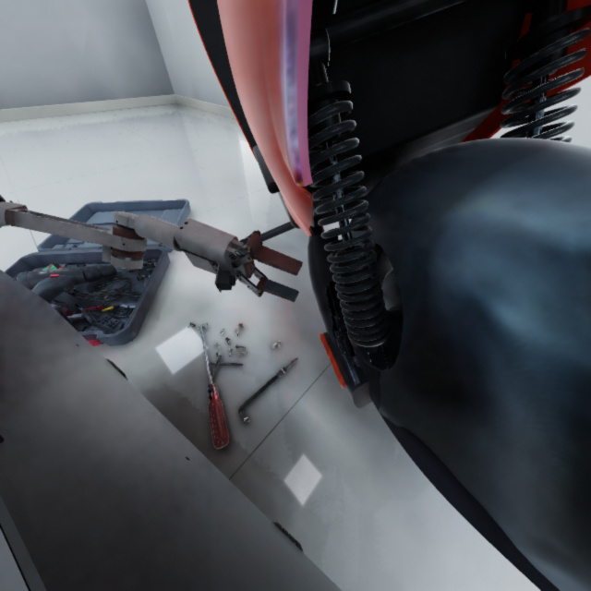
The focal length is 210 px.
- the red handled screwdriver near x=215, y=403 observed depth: 39.0cm
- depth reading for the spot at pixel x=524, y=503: 12.7cm
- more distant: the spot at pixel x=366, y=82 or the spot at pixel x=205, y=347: The spot at pixel x=205, y=347
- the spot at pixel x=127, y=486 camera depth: 7.7cm
